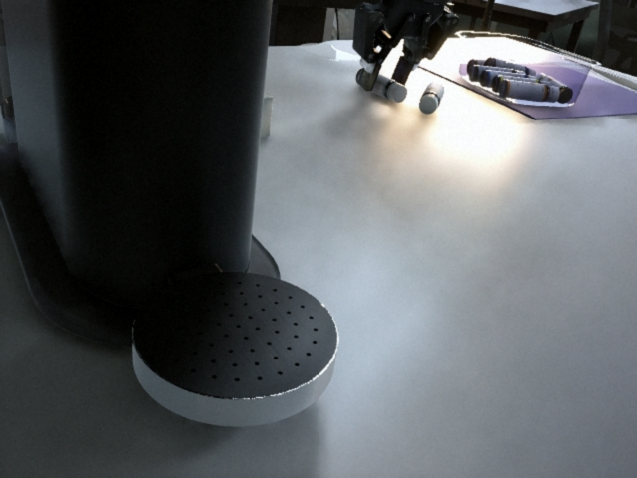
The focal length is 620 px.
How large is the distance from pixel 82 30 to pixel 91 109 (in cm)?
3.3

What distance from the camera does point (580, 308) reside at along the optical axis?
39.3cm

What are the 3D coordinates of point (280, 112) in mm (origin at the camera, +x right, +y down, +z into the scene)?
(-41, -136, 664)

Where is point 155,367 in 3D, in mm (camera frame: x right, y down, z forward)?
(-64, 51, 244)

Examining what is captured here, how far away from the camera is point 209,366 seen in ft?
0.81

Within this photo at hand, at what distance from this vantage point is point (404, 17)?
691 millimetres

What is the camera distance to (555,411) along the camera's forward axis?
11.99 inches

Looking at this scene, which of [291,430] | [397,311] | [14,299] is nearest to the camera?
[291,430]

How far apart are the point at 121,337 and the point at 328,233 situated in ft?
0.59

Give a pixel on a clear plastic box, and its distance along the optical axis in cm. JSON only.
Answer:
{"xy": [487, 60], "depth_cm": 82.5}

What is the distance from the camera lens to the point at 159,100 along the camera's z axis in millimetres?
262

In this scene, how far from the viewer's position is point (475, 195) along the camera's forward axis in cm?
53.2

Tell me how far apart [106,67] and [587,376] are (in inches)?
11.19

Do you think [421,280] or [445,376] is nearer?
[445,376]

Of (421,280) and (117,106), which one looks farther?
(421,280)

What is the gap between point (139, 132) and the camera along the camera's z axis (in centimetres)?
26.8

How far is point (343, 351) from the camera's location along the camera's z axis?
32.4 centimetres

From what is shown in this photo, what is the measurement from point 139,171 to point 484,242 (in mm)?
272

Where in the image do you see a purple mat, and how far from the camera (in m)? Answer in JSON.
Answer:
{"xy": [621, 98], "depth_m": 0.933}
